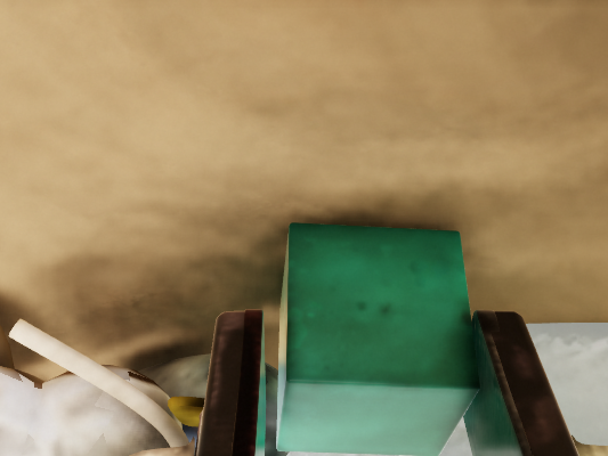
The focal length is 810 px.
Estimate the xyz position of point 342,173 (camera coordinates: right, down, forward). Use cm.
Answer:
(0.6, -0.8, 12.5)

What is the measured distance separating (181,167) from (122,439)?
0.132 ft

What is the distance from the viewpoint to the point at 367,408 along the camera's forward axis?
126 mm

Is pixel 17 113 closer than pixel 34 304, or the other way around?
pixel 17 113

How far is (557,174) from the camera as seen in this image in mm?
119

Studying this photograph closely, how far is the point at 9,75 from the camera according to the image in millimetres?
107

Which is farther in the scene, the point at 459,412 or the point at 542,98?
the point at 459,412

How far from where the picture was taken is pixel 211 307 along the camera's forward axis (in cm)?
15.6

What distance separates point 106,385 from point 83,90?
40mm

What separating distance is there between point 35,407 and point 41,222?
31 mm

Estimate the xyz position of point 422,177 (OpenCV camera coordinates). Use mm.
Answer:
(19, -8, 126)

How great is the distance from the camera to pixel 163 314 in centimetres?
15.5

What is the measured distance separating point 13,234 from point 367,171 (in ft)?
0.197

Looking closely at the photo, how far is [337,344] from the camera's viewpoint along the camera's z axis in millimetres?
122

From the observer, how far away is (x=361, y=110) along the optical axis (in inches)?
4.35

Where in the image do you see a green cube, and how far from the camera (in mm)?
(347, 316), 125 mm

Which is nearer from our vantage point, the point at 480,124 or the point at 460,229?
the point at 480,124

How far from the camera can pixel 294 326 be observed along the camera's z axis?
4.86 inches
